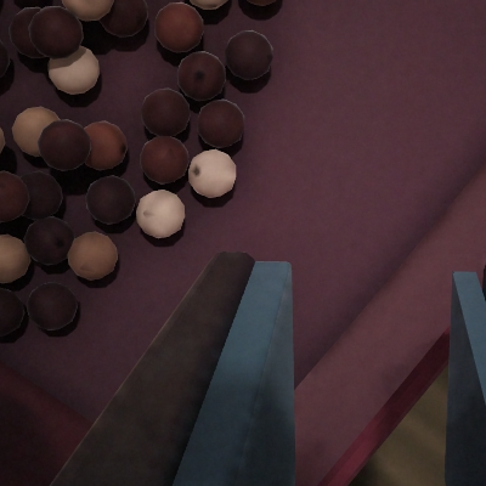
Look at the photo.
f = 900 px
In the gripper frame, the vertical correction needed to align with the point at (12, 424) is 30 mm down.
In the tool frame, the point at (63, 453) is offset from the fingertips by 46 mm left, 36 mm down and 45 mm forward.
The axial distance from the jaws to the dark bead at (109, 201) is 64 mm.
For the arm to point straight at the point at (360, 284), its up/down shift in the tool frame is 19 mm down.
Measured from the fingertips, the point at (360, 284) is 76 mm away.
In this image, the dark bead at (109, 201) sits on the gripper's left.
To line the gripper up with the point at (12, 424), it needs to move 52 mm left.
